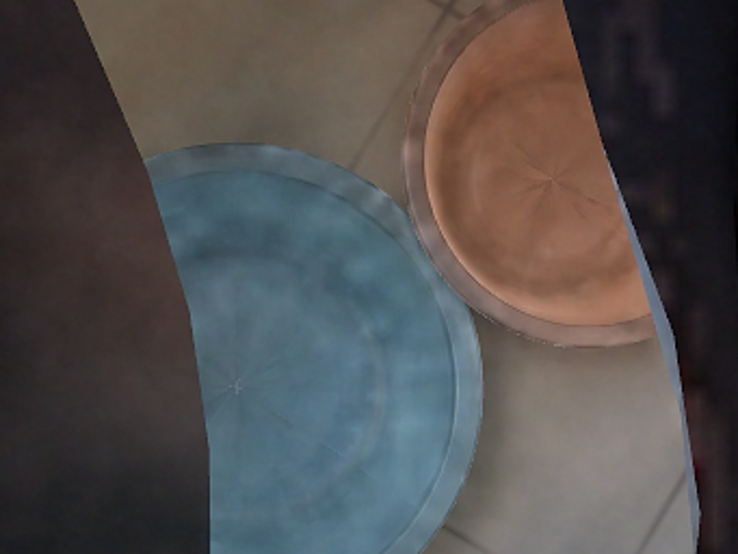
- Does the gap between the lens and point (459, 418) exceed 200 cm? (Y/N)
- N
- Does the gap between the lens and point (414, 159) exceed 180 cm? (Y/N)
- N
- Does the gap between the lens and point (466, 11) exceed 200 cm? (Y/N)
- N
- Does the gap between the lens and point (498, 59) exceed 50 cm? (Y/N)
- Y
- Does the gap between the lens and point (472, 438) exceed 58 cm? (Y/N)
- Y
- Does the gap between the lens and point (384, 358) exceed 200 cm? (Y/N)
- N
